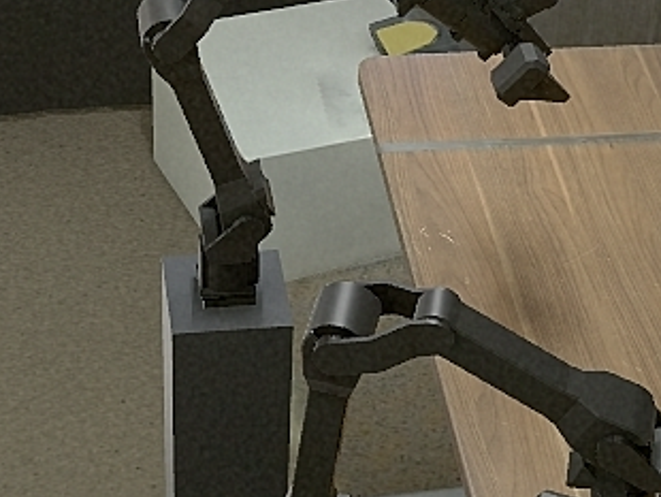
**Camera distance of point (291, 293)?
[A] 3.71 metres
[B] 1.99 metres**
A

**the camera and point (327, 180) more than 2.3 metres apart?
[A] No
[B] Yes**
B

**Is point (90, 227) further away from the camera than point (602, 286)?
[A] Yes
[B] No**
A

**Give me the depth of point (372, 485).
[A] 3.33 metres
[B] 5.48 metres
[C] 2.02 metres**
A

